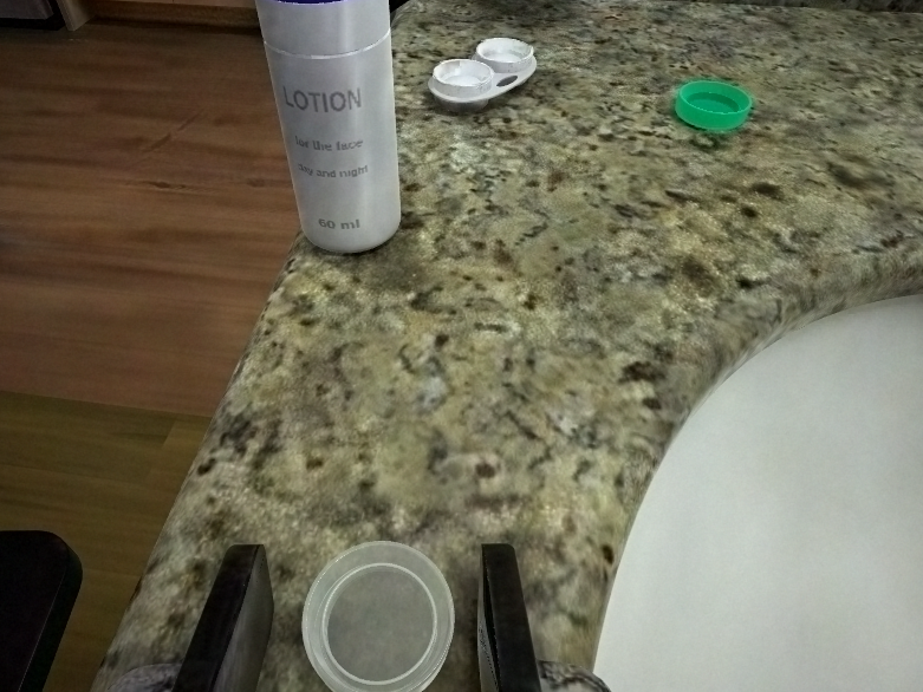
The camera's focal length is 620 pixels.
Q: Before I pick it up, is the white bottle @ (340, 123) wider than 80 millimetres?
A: No.
